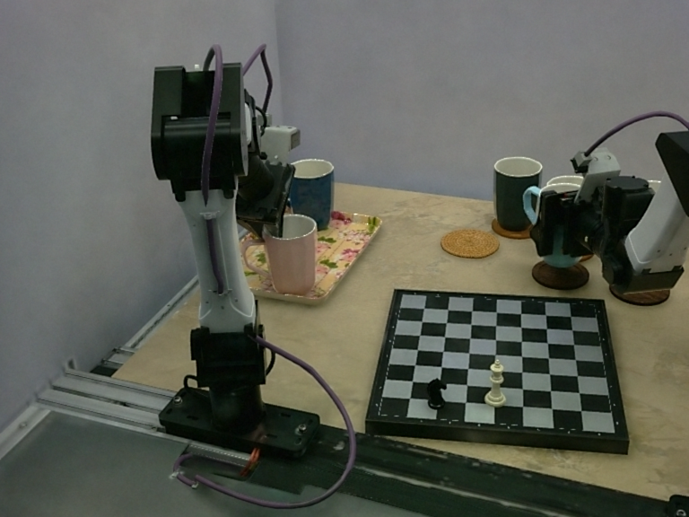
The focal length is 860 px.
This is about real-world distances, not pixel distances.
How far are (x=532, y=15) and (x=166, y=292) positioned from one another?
2.585 ft

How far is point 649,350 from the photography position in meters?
1.201

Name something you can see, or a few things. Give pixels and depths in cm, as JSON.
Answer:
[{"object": "pink cup", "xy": [300, 259], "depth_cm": 130.7}]

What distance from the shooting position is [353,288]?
4.525 ft

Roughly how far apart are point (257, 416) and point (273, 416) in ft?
0.089

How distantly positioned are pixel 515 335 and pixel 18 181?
0.694 metres

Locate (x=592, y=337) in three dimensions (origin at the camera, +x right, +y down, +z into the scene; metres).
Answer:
(0.347, 0.111, 1.196)

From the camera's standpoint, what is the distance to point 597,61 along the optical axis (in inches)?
58.30

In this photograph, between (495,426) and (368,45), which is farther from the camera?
(368,45)

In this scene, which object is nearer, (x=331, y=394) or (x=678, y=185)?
(x=678, y=185)

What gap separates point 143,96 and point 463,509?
2.497 feet

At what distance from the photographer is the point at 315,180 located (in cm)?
147.9

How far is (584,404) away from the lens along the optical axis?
1.072 meters

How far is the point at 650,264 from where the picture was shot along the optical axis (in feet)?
3.442

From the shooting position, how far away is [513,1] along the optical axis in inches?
58.44

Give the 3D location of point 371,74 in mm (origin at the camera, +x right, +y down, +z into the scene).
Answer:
(53, -355, 1645)

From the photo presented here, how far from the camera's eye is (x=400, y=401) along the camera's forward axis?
3.583ft

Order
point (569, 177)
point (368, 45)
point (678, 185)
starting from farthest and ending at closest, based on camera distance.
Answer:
point (368, 45), point (569, 177), point (678, 185)
